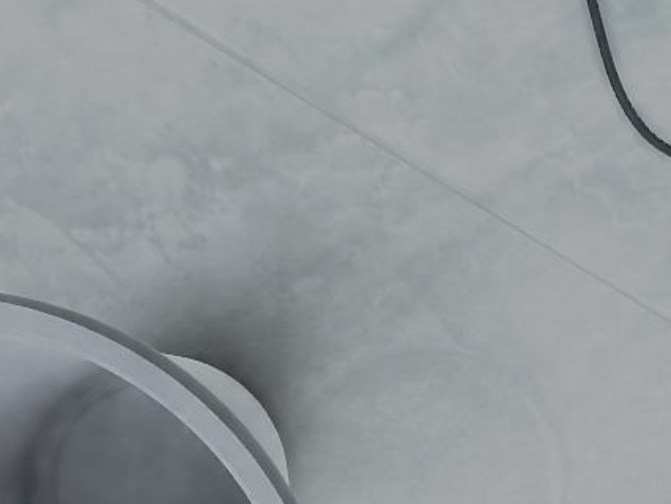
depth reading for point (300, 222) ... 42 cm
distance camera to point (13, 68) ... 43 cm
camera depth of point (120, 478) ... 39 cm
Distance (point (120, 478), point (646, 301)) ... 37 cm
point (646, 301) distance from lens ... 41 cm
estimated depth of point (156, 268) ... 41 cm
